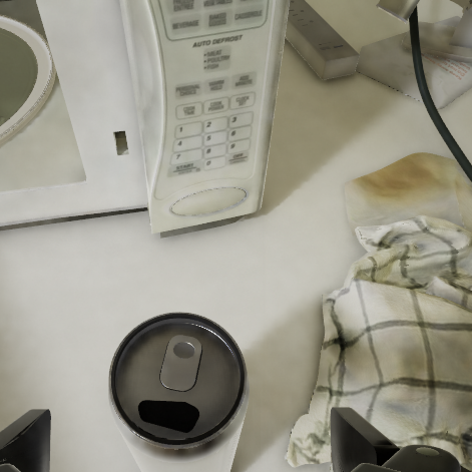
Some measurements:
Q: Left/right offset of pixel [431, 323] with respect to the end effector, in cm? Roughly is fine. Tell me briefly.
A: It's 16cm right.
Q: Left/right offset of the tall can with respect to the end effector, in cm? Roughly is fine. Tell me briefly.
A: It's 1cm left.
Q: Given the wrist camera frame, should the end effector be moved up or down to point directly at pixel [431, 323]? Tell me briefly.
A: Up, in the image.
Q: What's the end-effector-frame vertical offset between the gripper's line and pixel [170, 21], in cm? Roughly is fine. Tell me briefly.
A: Looks like 19cm up.
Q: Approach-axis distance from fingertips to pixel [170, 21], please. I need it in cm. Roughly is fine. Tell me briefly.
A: About 8cm, forward only.
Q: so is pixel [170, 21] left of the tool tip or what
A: yes
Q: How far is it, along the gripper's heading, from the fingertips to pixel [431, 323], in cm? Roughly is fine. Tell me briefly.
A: Approximately 15cm.
